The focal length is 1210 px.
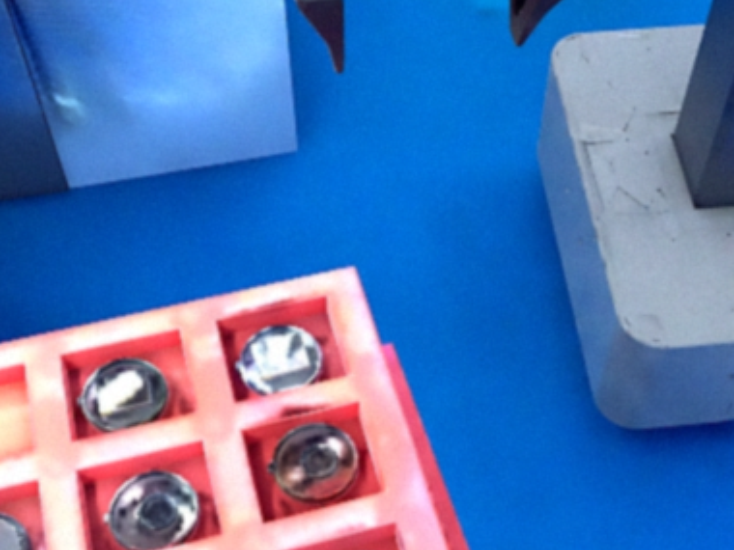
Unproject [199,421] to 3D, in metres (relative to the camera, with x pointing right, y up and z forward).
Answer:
(-0.086, -0.075, 0.620)

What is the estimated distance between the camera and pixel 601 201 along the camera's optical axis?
56.52 inches

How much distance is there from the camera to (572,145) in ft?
4.894

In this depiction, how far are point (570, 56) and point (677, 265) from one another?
1.154ft

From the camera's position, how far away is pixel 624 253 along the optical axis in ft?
4.561

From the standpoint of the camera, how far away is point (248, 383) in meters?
0.642

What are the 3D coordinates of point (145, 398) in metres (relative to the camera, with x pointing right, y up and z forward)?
(-0.115, -0.064, 0.631)

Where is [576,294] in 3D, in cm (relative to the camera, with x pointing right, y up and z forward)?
(26.9, -2.5, 154.0)

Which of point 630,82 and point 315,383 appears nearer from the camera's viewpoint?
point 315,383

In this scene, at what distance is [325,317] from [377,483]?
0.352ft

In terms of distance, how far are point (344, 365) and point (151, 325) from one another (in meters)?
0.107

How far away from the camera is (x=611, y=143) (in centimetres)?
148.9

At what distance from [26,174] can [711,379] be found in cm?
99.0

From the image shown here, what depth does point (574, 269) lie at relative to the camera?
153.9cm

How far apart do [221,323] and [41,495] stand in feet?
0.430

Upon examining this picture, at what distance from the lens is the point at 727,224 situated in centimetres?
141.5

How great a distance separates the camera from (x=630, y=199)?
143.8 centimetres

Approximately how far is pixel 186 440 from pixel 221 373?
43 millimetres

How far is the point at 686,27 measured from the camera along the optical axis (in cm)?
160.7
